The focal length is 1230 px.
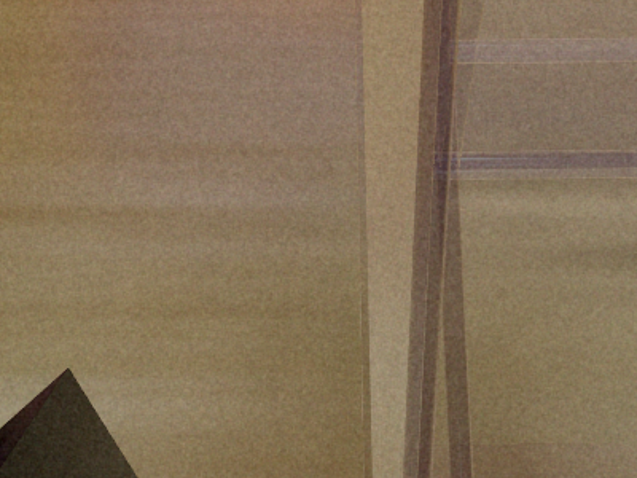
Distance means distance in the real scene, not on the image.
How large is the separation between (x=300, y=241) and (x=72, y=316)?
36 mm

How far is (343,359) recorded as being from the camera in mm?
179

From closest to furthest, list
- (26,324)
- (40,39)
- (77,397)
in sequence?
(77,397) < (26,324) < (40,39)

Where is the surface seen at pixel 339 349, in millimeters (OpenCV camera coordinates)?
(3, 16, 180)

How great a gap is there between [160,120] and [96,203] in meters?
0.018

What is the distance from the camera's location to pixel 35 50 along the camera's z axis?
20.9 cm

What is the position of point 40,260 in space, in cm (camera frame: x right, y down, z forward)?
(-4.2, 0.3, 18.9)

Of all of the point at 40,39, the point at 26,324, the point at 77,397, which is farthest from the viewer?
the point at 40,39

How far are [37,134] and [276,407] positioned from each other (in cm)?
6.2

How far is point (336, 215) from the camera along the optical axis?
7.54 inches

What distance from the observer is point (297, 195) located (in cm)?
19.4

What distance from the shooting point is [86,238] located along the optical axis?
0.625ft

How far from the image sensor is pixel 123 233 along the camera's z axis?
19.1cm

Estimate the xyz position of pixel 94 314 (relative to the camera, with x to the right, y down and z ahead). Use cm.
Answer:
(-3.3, 1.1, 18.4)

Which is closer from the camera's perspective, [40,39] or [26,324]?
[26,324]

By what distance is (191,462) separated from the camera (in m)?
0.172

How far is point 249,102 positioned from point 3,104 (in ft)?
0.131

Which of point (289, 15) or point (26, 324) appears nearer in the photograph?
point (26, 324)

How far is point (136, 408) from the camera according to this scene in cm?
17.6

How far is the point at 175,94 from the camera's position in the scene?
20.4 cm

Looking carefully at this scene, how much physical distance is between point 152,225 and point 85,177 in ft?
0.046

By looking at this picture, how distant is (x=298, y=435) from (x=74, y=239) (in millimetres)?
48

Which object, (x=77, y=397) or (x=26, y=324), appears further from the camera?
(x=26, y=324)
